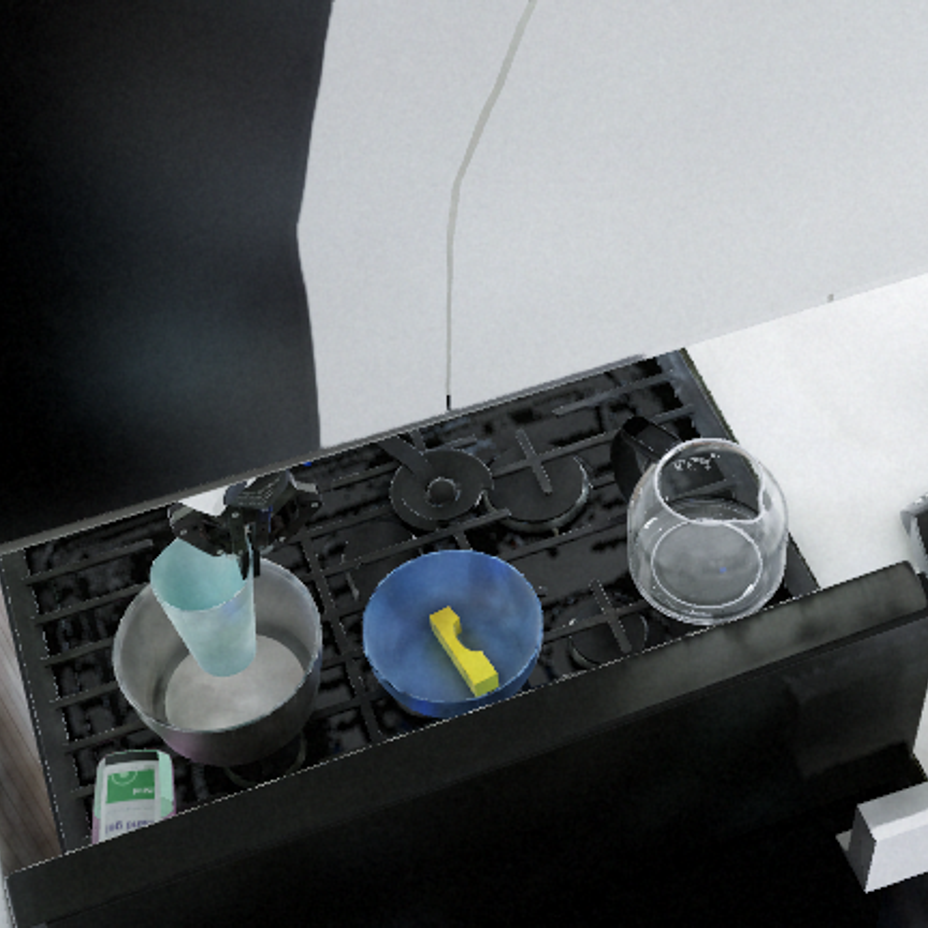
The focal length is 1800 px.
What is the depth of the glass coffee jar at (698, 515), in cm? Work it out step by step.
Real span ≈ 14.7 cm
Opposite edges: (627, 528), (785, 500)
Span in the image = √((785 - 627)² + (528 - 500)²) = 160 px
Depth = focal length · real span / span in the image = 1800 · 14.7 / 160 = 165.4 cm
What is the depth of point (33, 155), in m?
0.726
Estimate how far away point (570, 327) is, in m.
0.902
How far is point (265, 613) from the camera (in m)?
1.741
